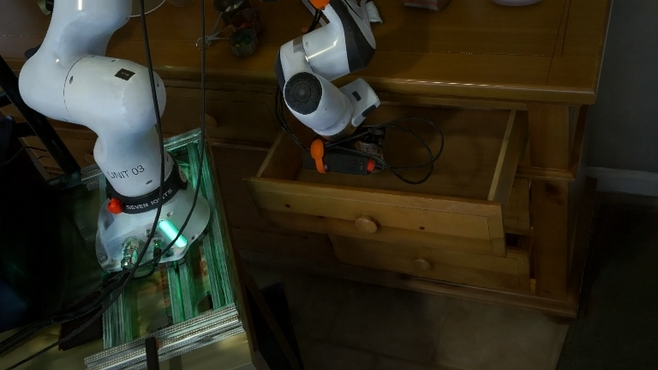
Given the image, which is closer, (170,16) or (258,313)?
(258,313)

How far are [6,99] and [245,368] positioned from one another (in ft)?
2.36

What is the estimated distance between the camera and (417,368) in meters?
1.94

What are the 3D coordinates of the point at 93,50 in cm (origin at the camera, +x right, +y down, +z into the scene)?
(-36.6, -21.0, 111.9)

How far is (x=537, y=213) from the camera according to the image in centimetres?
164.4

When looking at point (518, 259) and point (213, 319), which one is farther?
point (518, 259)

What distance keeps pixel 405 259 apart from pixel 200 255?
701 mm

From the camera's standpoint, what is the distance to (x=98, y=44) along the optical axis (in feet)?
3.69

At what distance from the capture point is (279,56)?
4.230 ft

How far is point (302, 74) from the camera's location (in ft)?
4.01

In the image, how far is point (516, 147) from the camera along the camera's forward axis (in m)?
1.49

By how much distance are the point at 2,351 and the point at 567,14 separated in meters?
1.23

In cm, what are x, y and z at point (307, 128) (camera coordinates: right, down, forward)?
(-5.1, -13.3, 168.0)

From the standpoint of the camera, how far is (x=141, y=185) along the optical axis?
120.8 centimetres

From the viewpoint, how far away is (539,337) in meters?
1.92

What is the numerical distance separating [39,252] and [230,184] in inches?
26.11

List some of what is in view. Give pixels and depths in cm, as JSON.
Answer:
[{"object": "metal measuring cup", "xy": [252, 45], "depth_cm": 155.6}]

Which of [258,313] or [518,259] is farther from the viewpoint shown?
[518,259]
